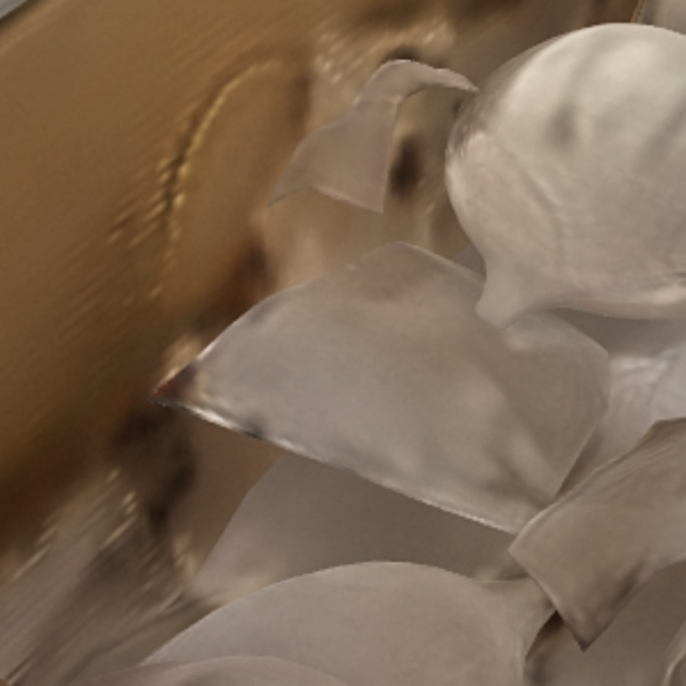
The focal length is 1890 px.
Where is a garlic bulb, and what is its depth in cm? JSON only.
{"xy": [593, 129], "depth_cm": 22.5}
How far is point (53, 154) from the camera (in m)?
0.189
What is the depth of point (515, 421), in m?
0.220
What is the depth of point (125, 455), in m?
0.213
